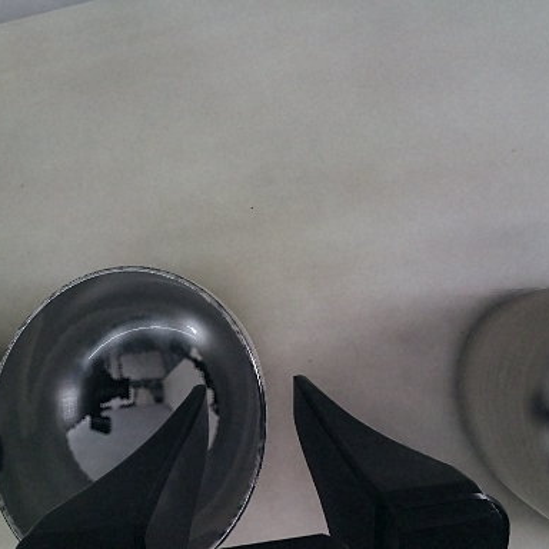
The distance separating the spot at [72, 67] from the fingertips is 13.2 in.
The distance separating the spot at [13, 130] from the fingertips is 12.7 in.
